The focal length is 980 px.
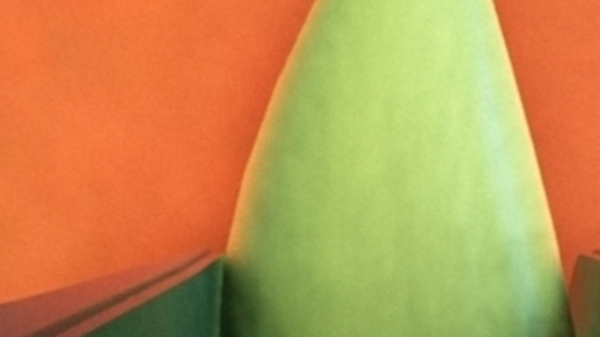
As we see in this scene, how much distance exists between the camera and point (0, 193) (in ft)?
0.364

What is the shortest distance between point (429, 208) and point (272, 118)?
0.67 inches

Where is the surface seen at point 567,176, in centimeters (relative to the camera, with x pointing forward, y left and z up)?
(11.6, -3.2, -0.1)

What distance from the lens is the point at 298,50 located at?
0.084 meters

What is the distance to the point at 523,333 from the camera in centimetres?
7.1

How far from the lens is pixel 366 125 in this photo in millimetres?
75

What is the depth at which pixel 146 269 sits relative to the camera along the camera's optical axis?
68 millimetres

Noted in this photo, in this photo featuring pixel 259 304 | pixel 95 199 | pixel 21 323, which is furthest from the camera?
pixel 95 199

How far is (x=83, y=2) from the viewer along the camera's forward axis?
11.4 centimetres

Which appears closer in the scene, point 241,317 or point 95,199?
point 241,317

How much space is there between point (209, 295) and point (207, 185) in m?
0.036

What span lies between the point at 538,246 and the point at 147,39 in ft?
0.186

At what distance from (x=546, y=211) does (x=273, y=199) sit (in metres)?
0.023

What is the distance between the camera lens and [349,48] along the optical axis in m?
0.079

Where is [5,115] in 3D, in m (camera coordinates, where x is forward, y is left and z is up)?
(0.112, 0.033, 0.006)

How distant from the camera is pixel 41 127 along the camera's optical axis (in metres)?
0.112

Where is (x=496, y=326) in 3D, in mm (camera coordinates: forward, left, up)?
(70, -14, -11)

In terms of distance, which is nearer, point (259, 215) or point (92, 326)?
point (92, 326)

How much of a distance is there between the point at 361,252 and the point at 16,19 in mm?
60

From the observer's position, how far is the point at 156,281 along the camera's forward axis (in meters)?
0.063

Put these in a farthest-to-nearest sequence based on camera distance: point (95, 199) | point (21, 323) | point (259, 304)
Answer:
point (95, 199)
point (259, 304)
point (21, 323)
